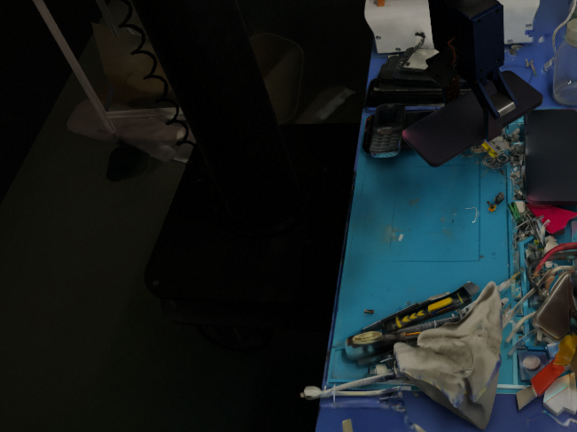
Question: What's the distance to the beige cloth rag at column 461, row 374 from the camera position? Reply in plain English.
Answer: It's 78.5 cm away.

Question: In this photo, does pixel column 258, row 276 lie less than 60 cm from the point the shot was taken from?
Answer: No

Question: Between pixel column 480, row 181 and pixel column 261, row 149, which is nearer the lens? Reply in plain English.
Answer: Closer: pixel column 480, row 181

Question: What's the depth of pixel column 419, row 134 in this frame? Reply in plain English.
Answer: That's 90.6 cm.

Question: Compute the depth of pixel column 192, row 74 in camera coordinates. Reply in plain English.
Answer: Depth: 121.6 cm.

